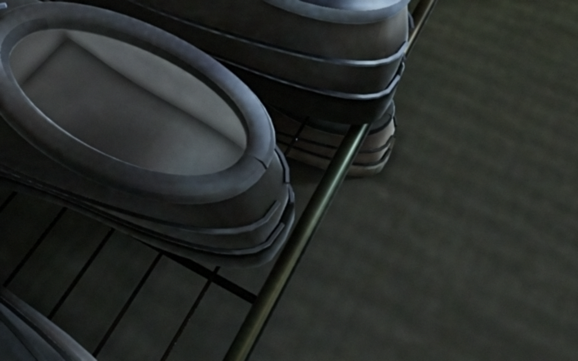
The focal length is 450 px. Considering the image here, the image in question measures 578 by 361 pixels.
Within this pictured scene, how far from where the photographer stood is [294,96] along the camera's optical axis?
0.754 feet

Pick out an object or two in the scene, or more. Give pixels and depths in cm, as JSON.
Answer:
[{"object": "shoe rack", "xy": [253, 316], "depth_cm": 20.6}, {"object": "blue-grey shoe", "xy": [143, 138], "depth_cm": 20.9}]

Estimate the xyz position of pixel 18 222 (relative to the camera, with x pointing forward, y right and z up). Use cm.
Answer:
(32.3, -19.4, -3.0)

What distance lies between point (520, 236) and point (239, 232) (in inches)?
9.71

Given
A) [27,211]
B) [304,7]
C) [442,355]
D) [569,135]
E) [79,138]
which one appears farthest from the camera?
[569,135]

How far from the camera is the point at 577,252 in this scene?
0.321 metres

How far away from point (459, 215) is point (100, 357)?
264mm

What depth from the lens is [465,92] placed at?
0.377 m

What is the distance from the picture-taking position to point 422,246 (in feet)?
1.053

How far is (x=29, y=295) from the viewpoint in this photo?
0.990 ft

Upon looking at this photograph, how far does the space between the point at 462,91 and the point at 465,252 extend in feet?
0.459

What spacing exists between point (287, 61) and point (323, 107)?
3.3cm

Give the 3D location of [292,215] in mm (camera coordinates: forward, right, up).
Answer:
(202, 1, -16)

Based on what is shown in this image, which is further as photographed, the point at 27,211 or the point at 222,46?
the point at 27,211

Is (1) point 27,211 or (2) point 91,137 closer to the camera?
(2) point 91,137

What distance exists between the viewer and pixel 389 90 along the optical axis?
0.221 meters

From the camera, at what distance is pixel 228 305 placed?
0.301 meters

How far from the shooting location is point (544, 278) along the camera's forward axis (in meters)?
0.313
